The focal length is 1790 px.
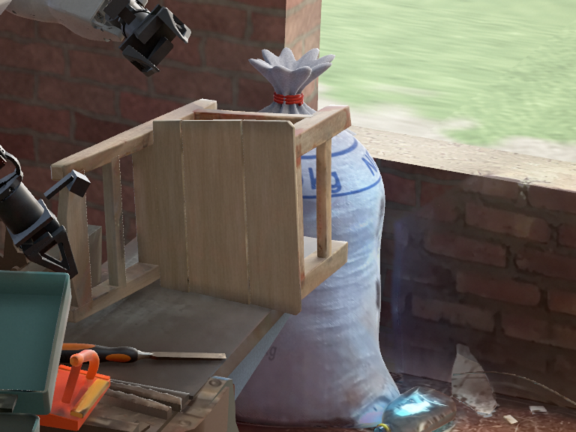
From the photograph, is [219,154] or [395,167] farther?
[395,167]

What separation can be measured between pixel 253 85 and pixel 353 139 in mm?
350

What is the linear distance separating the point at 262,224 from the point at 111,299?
26.4cm

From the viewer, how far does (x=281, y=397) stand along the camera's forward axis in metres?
4.226

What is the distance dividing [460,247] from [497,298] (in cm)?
15.5

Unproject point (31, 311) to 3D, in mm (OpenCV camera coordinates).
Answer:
(-350, 131, 2451)

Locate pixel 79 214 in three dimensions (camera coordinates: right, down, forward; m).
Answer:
(-0.313, -0.003, 2.700)

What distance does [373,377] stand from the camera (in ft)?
14.095

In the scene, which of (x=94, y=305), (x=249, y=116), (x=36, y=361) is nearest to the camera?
(x=36, y=361)

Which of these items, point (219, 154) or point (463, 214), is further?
point (463, 214)

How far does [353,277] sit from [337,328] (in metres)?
0.126

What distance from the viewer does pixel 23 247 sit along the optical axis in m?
2.543

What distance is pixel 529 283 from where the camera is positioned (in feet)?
14.308

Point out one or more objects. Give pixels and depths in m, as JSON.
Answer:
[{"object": "light brown wooden chair", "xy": [198, 173], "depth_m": 2.853}]

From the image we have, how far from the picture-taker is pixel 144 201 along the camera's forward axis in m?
2.906

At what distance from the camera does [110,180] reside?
277.2cm

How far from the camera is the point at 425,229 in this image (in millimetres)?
4428

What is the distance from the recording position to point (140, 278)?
9.440 ft
